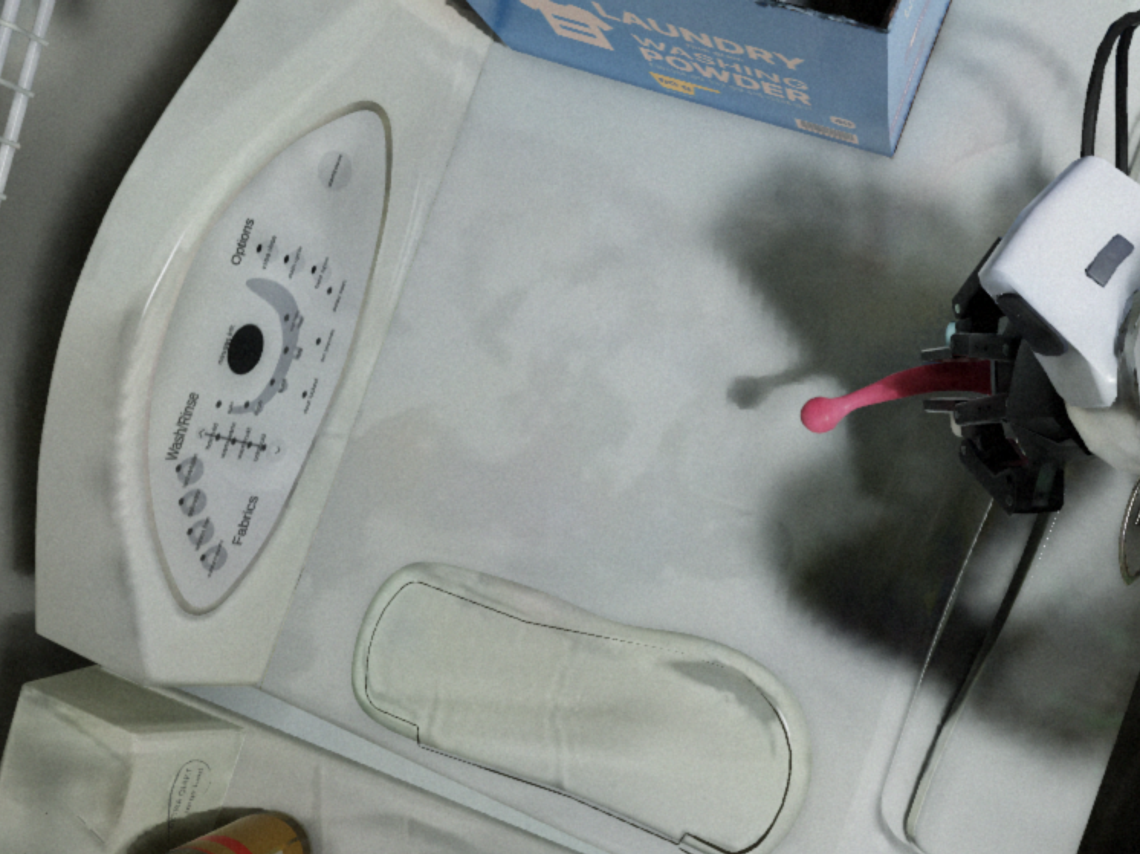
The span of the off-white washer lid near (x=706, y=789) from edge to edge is 124 mm.
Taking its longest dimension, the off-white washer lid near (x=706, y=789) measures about 324 mm.
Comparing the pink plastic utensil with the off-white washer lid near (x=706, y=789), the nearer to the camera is the pink plastic utensil.
